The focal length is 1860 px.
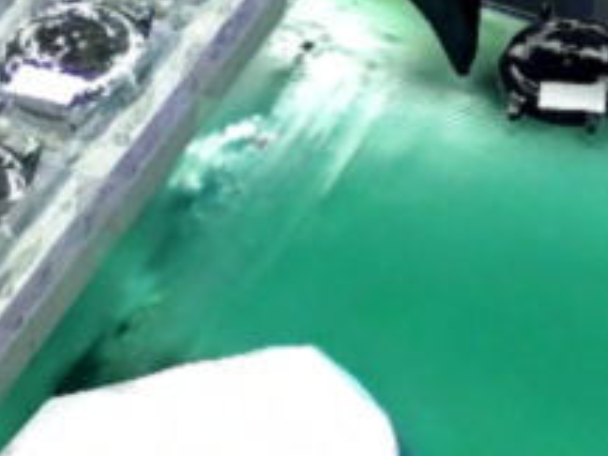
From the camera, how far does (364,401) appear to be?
0.501m

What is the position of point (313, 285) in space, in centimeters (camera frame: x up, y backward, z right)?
(-1.7, -53.7, 0.3)

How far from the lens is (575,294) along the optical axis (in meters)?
0.527

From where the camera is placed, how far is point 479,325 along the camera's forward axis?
20.55 inches

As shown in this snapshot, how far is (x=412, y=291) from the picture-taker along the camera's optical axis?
1.747ft

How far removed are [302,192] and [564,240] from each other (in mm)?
81

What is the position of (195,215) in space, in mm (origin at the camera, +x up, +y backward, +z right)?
(4, -559, -32)

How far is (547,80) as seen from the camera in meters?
0.572

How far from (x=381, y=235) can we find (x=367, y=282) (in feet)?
0.062

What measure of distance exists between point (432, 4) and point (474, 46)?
1.83 inches

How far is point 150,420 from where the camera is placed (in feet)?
1.636

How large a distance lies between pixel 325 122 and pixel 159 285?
81 millimetres

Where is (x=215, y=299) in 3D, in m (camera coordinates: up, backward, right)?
(-0.021, -0.536, -0.025)

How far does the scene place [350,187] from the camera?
56.3cm

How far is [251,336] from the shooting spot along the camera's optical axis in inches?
20.68

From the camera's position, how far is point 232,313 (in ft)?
1.744
